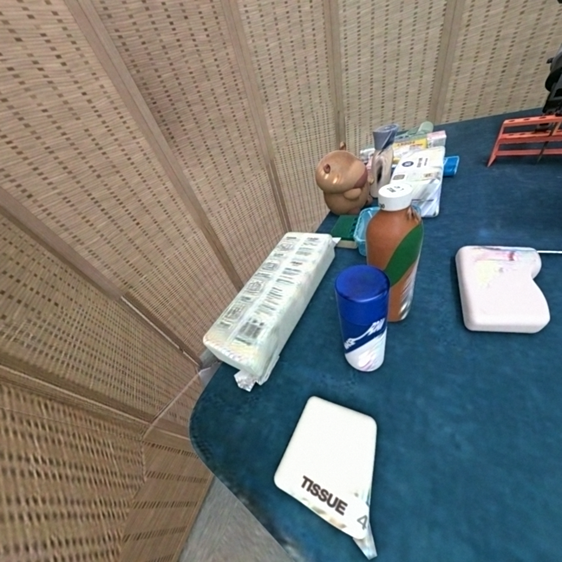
Determine whether the blue capped bottle located at (356,341) or the large white paper roll pack located at (288,282) is closer to the camera. Use a full sentence.
Answer:
The nearer to the camera, of the blue capped bottle located at (356,341) and the large white paper roll pack located at (288,282), is the blue capped bottle.
Determine whether the white packet located at (335,478) or the surface at (337,229) is closer to the camera. Use a full sentence.
Answer:
The nearer to the camera, of the white packet located at (335,478) and the surface at (337,229), is the white packet located at (335,478).
Determine whether the surface at (187,140) or the surface at (59,268) is closer to the camera. Use a full sentence.
Answer:
The nearer to the camera, of the surface at (187,140) and the surface at (59,268), is the surface at (59,268).
Determine whether the surface at (403,37) or the surface at (169,551) is closer to the camera. Use a full sentence.
Answer:
The nearer to the camera, of the surface at (403,37) and the surface at (169,551), is the surface at (169,551).
Determine whether the surface at (84,409) or the surface at (208,267) is closer to the camera. Use a full sentence.
Answer:
The nearer to the camera, of the surface at (84,409) and the surface at (208,267), is the surface at (84,409).
Length of the straight line joining the white packet located at (335,478) and the blue capped bottle located at (356,341)? Use a full sentence.
Answer:
The direct distance between the white packet located at (335,478) and the blue capped bottle located at (356,341) works out to 13.3cm.
How distant is the large white paper roll pack located at (288,282) from the surface at (208,267)? Use a full sentence.
Answer:
The 3D distance between the surface at (208,267) and the large white paper roll pack located at (288,282) comes to 88.9cm.
